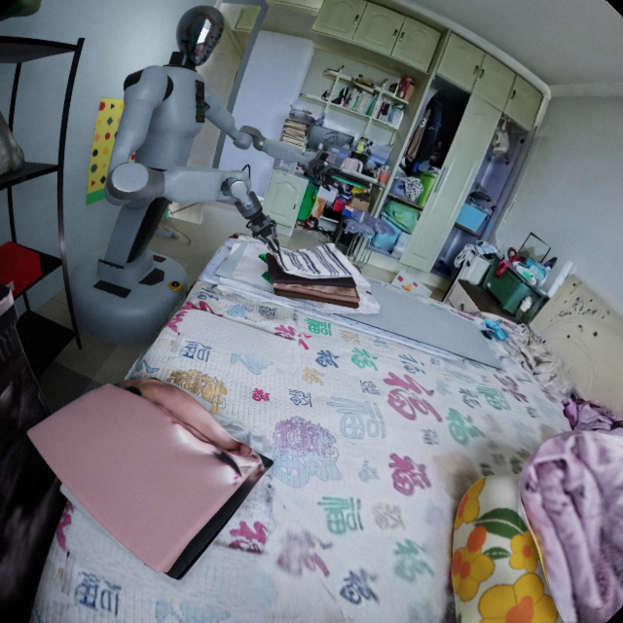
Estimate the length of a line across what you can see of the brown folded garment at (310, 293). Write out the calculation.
Real size ≈ 32.0 cm
Opposite edges: (274, 291), (360, 298)
Apparent size = √((360 − 274)² + (298 − 291)²) = 86 px
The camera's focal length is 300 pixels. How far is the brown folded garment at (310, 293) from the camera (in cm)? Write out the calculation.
Depth = focal length × real size ÷ apparent size = 300 × 32.0 ÷ 86 = 111.6 cm
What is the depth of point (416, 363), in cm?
100.5
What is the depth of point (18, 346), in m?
0.293
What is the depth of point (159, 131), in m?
0.765
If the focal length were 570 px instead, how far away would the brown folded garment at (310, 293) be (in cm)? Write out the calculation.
Depth = focal length × real size ÷ apparent size = 570 × 32.0 ÷ 86 = 212.1 cm
